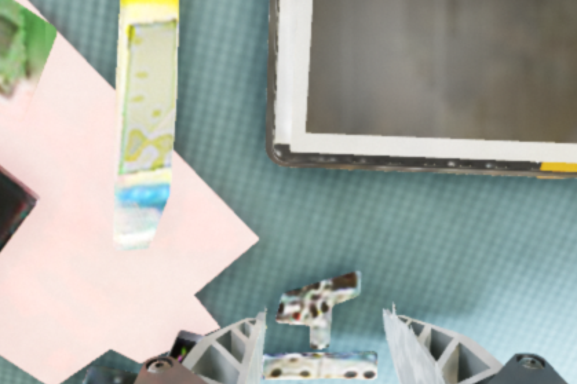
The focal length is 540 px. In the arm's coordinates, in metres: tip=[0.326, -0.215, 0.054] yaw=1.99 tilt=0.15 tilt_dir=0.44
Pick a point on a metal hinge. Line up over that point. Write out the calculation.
Metal hinge: at (292, 307)
Spot straight below the gripper: (323, 290)
Offset right in the image ≈ -0.011 m
Offset up in the image ≈ -0.007 m
Image right, in the arm's axes = (cos(yaw), sin(yaw)) = (cos(1.99), sin(1.99)) = (-0.407, 0.913)
Image up, in the arm's axes = (-sin(yaw), cos(yaw)) = (-0.913, -0.407)
Move = offset right · image right + offset up · image up = -0.011 · (-0.407, 0.913) + (-0.007) · (-0.913, -0.407) = (0.011, -0.007) m
Goal = tip + move = (0.326, -0.215) + (0.011, -0.007) = (0.337, -0.222) m
Distance to move = √(0.011² + (-0.007)²) = 0.013 m
Lined up to begin with (within 0.02 m)? 0.013 < 0.02, so yes
